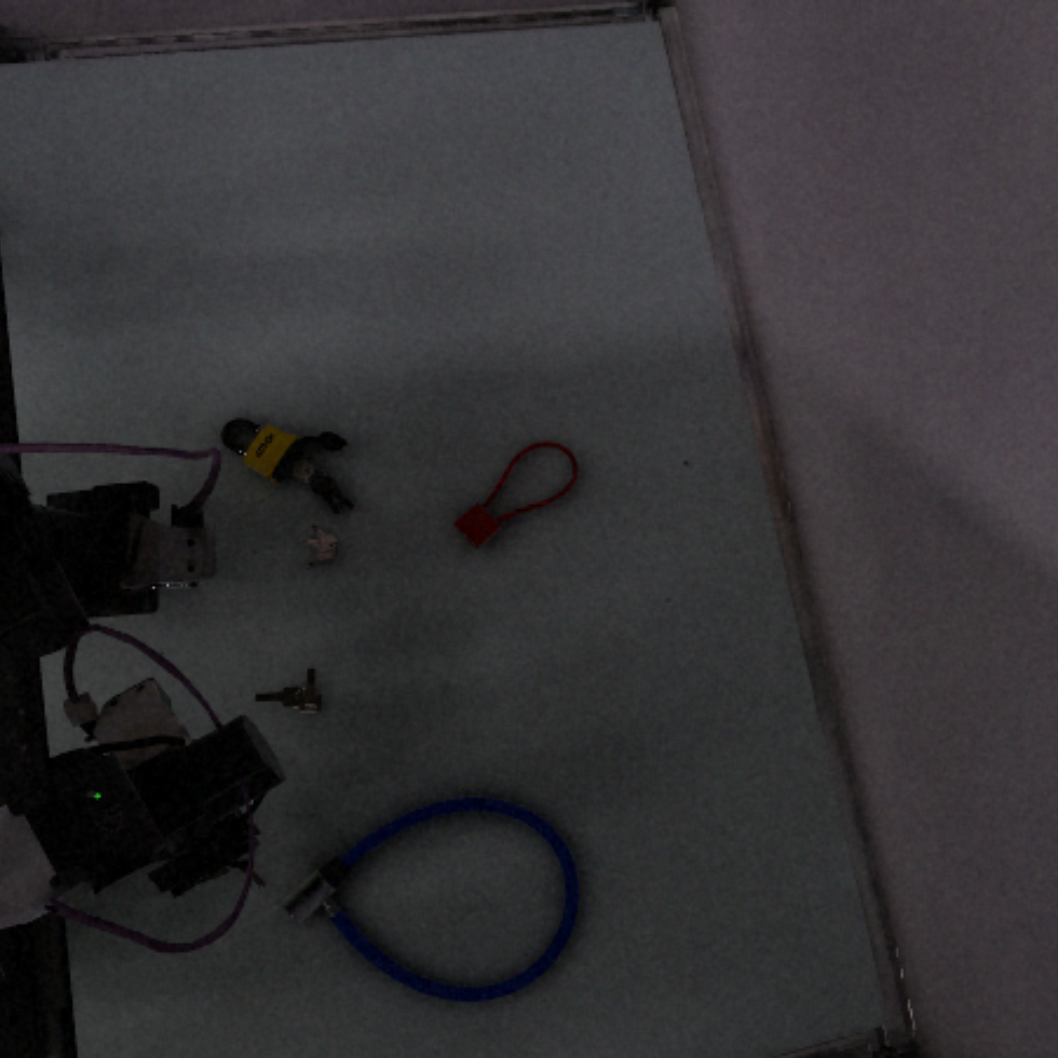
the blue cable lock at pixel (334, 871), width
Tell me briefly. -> Best guess: 20.5 cm.
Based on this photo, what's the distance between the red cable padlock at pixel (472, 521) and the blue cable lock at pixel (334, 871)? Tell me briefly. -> ~34.1 cm
